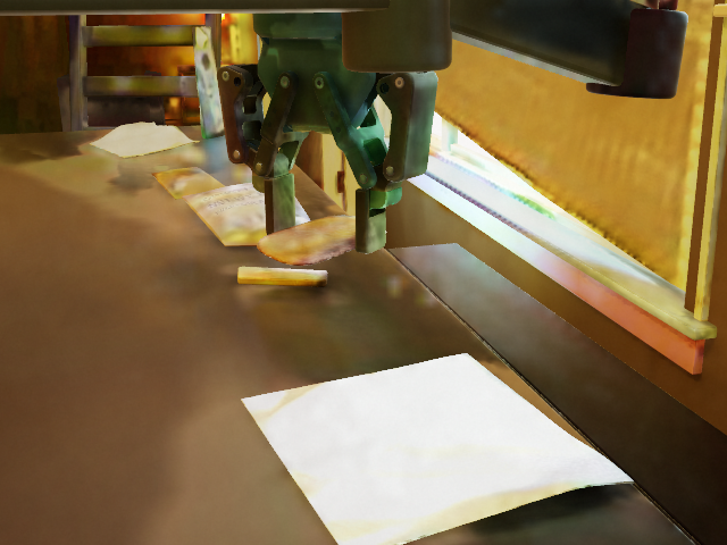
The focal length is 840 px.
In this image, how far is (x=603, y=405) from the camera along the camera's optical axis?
3.824 feet

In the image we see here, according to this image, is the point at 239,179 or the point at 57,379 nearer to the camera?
the point at 57,379

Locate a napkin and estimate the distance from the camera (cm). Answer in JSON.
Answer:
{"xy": [149, 136], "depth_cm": 165.4}

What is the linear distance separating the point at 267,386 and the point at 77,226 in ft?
1.802

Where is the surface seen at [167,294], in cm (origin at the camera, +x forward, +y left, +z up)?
(75.6, 17.7, -2.0)

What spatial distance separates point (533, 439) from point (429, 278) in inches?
50.24

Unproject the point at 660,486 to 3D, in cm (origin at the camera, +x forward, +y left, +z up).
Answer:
(96.4, -34.4, -24.8)

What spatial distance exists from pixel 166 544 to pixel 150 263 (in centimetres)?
49.3

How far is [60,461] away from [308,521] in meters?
0.157

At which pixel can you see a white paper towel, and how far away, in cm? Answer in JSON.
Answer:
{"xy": [385, 480], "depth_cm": 44.0}

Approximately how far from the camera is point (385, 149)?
0.479m

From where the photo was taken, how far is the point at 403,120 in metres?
0.441

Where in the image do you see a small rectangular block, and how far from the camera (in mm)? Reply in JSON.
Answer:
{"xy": [252, 274], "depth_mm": 785}

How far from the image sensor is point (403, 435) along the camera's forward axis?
48.8 cm

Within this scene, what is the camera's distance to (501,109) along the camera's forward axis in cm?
207.3

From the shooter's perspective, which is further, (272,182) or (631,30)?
(272,182)

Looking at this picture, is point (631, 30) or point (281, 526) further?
point (281, 526)

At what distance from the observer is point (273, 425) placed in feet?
1.653

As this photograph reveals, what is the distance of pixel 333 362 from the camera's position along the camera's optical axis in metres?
0.599

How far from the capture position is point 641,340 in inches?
58.67
